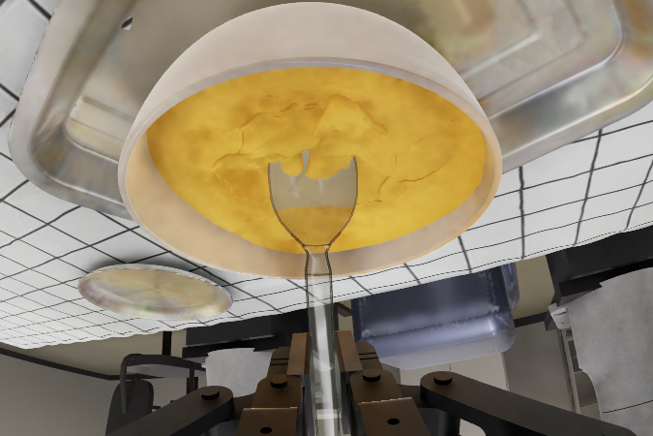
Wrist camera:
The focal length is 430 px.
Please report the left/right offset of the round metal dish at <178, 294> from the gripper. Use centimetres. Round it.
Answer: That's 12 centimetres left.
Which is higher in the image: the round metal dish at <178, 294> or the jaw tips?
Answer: The round metal dish at <178, 294> is higher in the image.
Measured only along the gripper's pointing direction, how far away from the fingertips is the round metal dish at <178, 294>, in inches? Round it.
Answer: That'd be 8 inches.
